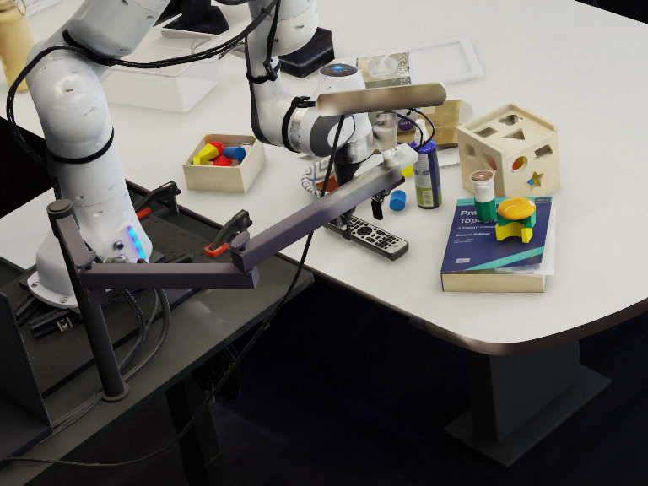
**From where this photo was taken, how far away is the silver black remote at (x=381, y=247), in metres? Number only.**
2.73

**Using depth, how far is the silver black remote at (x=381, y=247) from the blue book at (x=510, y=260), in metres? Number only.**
0.27

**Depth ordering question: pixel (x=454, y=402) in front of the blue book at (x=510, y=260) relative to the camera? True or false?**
false

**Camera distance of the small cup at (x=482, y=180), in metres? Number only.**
2.66

